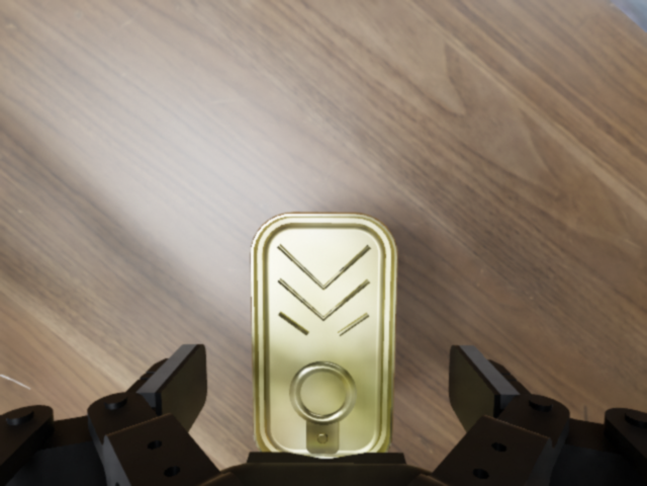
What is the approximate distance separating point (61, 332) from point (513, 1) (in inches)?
12.86

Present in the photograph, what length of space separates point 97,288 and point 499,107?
259mm

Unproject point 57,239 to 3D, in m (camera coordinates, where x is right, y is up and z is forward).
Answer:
(-0.161, 0.002, 0.241)

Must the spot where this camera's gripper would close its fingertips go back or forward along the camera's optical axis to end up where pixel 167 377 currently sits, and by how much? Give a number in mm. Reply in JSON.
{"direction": "back", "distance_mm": 35}

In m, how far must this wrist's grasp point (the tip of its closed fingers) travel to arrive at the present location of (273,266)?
0.041

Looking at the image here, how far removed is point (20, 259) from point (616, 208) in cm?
35.4

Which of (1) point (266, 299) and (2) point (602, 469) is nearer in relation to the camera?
(2) point (602, 469)

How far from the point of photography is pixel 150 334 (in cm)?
24.7

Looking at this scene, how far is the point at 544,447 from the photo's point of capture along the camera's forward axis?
0.071 m

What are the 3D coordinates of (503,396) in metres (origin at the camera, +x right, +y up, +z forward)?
(0.046, -0.039, 0.102)

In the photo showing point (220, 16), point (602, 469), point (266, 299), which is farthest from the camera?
point (220, 16)

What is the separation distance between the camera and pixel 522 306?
23.8 centimetres

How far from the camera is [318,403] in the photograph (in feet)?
0.517

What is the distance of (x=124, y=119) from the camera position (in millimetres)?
232

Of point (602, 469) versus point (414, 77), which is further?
point (414, 77)

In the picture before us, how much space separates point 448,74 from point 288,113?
9.2 cm

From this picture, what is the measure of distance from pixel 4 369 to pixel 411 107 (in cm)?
29.6

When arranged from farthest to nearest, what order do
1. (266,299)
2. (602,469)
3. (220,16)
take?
(220,16)
(266,299)
(602,469)

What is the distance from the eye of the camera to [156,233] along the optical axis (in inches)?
9.42

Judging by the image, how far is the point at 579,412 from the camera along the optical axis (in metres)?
0.245

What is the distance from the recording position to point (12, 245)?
24.3 cm

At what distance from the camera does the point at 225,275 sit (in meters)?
0.241

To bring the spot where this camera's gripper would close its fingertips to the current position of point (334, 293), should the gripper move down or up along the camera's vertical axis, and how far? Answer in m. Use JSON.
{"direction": "up", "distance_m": 0.025}

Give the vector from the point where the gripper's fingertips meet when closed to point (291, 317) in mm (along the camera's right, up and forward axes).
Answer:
(-14, 16, 7)

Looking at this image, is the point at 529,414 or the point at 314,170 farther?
the point at 314,170

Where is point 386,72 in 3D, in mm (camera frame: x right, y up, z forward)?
(35, 96, 225)

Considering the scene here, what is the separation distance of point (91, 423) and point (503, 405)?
98mm
